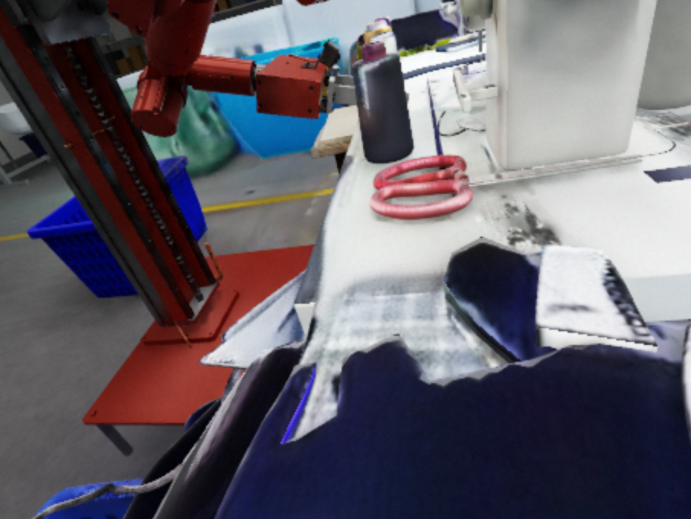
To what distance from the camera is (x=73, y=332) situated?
1.520 metres

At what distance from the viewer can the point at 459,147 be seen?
40.0cm

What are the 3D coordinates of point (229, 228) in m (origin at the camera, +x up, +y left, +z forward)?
(0.158, 0.591, 2.000)

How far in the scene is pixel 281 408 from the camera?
17.3 cm

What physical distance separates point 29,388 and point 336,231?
4.940 ft

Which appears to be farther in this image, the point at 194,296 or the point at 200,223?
the point at 200,223

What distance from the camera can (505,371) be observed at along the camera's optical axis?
155mm

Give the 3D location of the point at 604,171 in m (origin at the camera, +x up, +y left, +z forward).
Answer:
(0.065, -0.194, 0.300)

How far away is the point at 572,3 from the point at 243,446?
0.341 metres

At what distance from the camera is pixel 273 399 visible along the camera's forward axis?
0.215 m

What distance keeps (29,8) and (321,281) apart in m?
0.614

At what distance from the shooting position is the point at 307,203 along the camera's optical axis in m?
2.040

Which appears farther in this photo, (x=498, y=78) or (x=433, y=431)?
(x=498, y=78)

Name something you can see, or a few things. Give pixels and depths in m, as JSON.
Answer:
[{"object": "cord", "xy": [51, 510], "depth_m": 0.302}, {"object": "dark thread cones", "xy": [382, 87], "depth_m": 0.367}, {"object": "dark fabric offcut", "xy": [490, 278], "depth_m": 0.206}, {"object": "red handled scissors", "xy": [440, 180], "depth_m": 0.321}]

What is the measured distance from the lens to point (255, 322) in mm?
300

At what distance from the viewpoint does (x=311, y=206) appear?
199.7cm

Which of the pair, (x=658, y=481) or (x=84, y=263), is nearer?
(x=658, y=481)

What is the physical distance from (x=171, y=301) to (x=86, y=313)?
106.0 cm
